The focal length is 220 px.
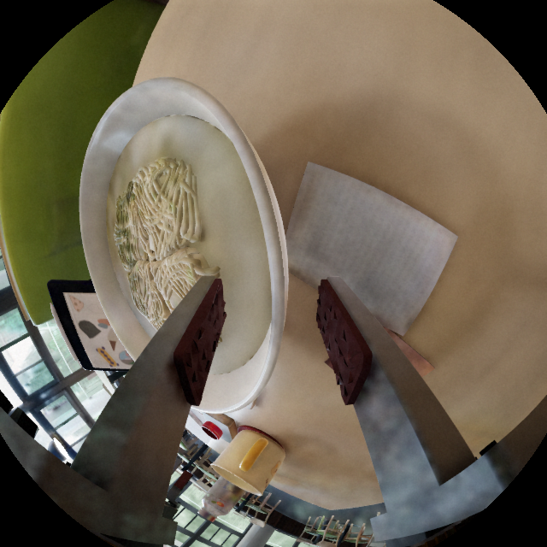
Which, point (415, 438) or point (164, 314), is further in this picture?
point (164, 314)

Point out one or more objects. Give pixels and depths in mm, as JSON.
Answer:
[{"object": "bottle", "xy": [224, 499], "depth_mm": 245}, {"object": "cream mug", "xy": [253, 474], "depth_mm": 214}, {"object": "black tablet", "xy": [76, 345], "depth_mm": 308}]

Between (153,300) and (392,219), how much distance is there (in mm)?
171

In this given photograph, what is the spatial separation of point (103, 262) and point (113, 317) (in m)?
0.05

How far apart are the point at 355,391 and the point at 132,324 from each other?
0.668 feet

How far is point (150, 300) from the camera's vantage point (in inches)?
5.49

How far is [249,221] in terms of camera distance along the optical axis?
8.5cm

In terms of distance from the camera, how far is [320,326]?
0.07 m

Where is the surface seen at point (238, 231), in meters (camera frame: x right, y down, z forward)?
(-0.015, -0.018, 0.089)

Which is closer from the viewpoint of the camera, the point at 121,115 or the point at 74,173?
the point at 121,115

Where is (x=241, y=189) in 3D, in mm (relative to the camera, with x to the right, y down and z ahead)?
(-13, -33, 82)

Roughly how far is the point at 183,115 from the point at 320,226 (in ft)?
0.37

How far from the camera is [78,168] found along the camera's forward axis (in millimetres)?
491

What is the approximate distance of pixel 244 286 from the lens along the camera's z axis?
97mm

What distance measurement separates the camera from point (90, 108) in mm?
399

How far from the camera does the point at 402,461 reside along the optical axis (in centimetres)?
2.0

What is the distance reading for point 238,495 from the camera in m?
0.26

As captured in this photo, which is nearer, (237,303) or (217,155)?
(217,155)
